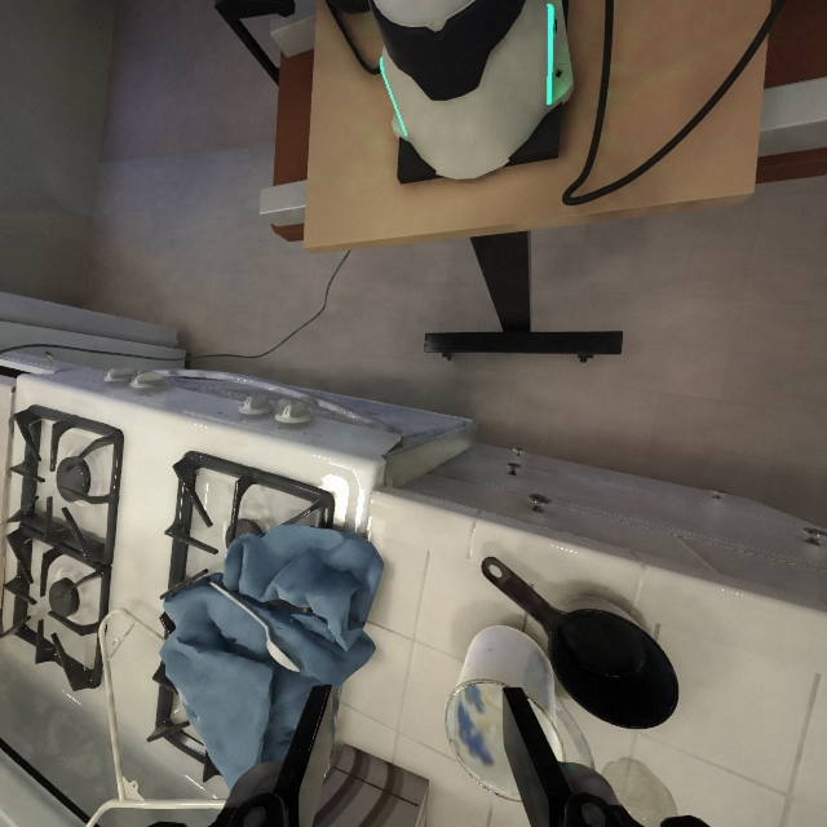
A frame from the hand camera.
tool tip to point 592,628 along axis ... 204 mm
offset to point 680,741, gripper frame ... 238 mm to the right, 177 mm down, 188 mm forward
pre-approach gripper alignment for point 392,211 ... 27 mm to the left, 362 mm up
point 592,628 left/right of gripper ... Right
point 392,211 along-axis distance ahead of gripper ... 264 mm
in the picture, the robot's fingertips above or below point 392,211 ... Below
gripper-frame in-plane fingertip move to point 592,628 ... 169 mm to the right, 88 mm down
